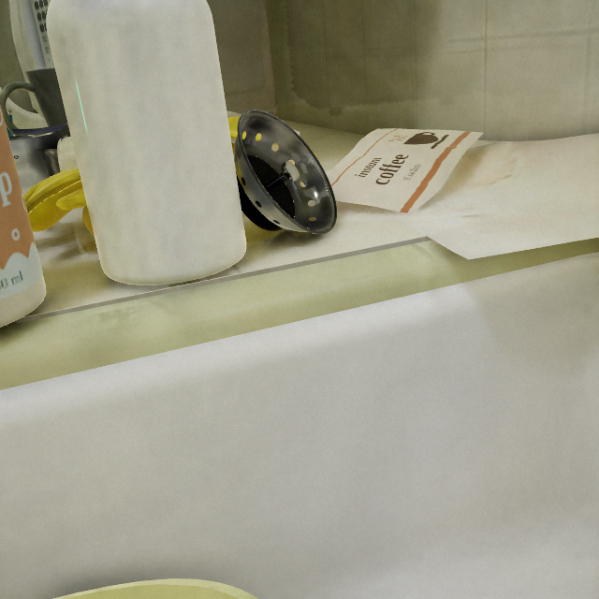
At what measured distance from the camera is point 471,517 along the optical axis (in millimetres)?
343

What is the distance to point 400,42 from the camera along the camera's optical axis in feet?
2.01

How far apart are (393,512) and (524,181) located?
0.720 ft

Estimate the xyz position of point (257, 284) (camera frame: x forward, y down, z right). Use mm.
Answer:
(298, -7, -20)

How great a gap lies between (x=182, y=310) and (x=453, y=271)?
0.450ft

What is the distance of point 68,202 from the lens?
1.107 ft

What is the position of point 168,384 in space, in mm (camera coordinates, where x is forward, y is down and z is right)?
(271, 36, -56)

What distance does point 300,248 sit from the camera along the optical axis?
0.33 metres

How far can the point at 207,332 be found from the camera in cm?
28.5

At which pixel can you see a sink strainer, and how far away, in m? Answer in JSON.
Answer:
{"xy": [255, 178], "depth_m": 0.315}

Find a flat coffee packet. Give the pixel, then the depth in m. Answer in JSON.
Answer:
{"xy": [421, 164], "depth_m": 0.428}

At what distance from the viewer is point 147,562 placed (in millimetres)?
286

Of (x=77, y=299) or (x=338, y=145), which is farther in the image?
(x=338, y=145)

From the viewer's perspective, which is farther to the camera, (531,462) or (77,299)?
(531,462)

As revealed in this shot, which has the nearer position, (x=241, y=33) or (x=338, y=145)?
(x=338, y=145)

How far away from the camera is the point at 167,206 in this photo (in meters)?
0.28

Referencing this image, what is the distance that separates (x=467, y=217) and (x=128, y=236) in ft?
0.61

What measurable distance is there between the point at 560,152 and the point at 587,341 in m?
0.14

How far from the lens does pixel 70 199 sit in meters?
0.34
